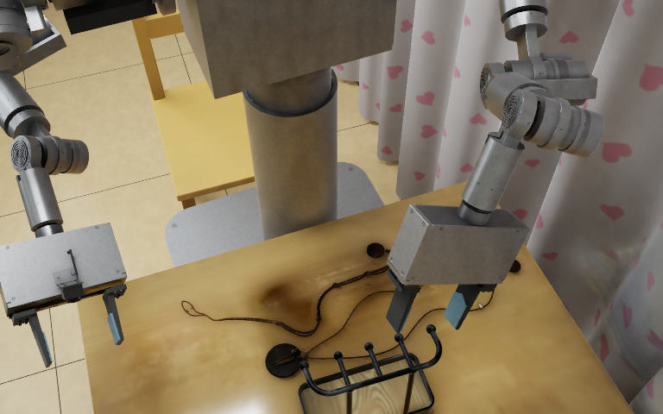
Relative to the camera, the black jewelry stand at (398, 382) sits at a depth of 109.9 centimeters.
The depth gap between the point at (287, 48) and the farther dark brown cord necklace at (336, 285) is 24.8 centimeters.
From the lens, the point at (418, 16) is about 171.1 centimeters away.
The point at (537, 69) has a depth from the camera of 95.3 centimeters.
